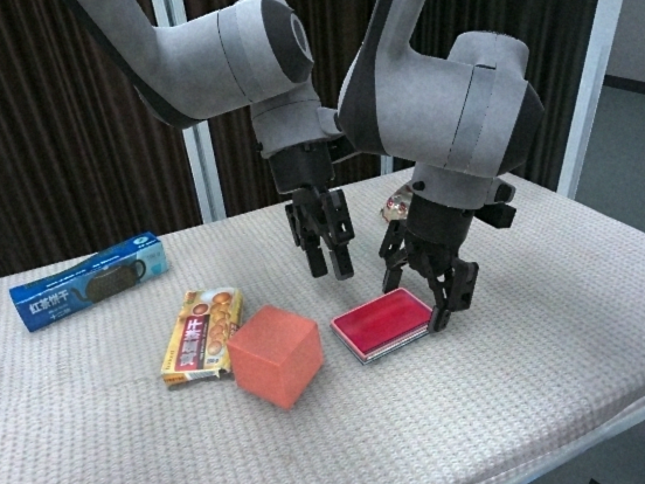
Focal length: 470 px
Query: Looking at this photo, what's the depth of the yellow snack box seen at 186,354? Round it.
Result: 57 cm.
Query: Depth estimate for the salmon pink cube seen at 288,340, please. Round it.
Result: 50 cm.
Query: Which of these is closer to the viewer: the point at 189,76 or the point at 42,281?
Result: The point at 189,76.
Query: Measure the straight-line distance from the point at 189,76 to the point at 341,229. Round it.
Result: 23 cm.
Query: Looking at this photo, would you say the blue cookie box seen at 111,267 is nearer to the camera than the point at 341,229?
Result: No.
